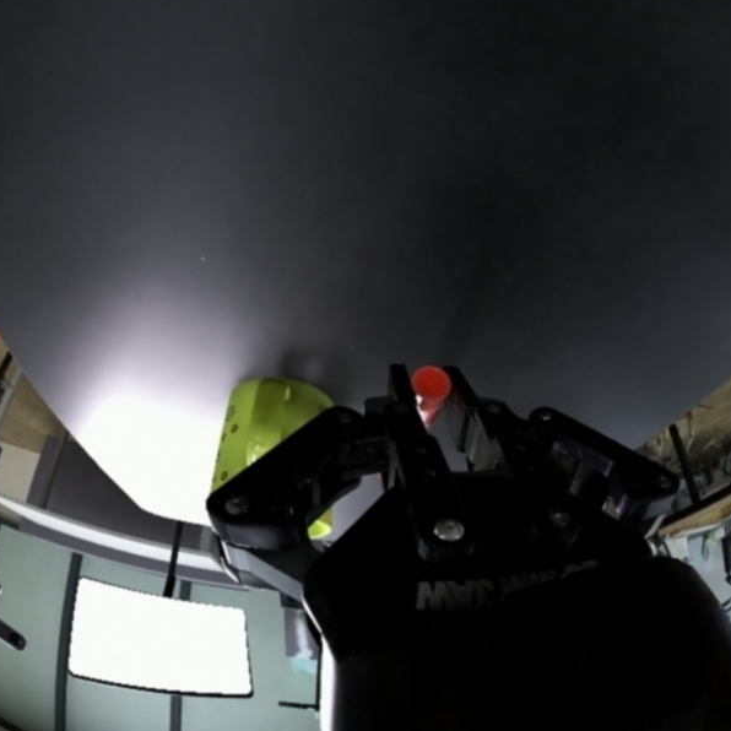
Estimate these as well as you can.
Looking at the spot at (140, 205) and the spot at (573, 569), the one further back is the spot at (140, 205).
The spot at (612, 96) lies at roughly 10.6 centimeters from the camera.
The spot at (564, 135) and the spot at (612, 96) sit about 2.9 centimeters from each other.
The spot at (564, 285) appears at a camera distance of 19.2 centimeters.
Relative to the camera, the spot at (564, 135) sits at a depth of 12.4 centimeters.
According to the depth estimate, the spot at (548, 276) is 18.8 centimeters from the camera.
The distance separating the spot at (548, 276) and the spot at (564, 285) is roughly 1.4 centimeters.
